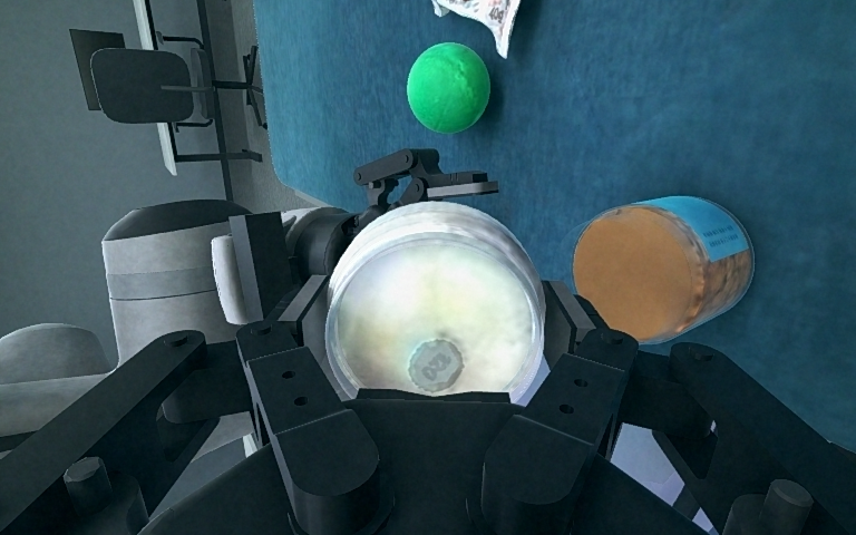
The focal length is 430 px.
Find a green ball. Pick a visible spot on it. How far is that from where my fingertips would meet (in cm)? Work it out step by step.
Where the fingertips would meet: at (436, 301), depth ≈ 15.4 cm
Green ball: at (449, 99), depth ≈ 30.0 cm
Forward = object depth - fingertip depth = 30.0 - 15.4 = 14.6 cm
Right of the fingertips ≈ 1.2 cm
Down from the fingertips ≈ -12.9 cm
Straight-line distance = sqrt(forward^2 + right^2 + down^2) = sqrt(14.6^2 + 1.2^2 + (-12.9)^2) = 19.5 cm
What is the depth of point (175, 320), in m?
0.323
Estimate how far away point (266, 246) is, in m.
0.289
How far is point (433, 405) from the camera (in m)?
0.084
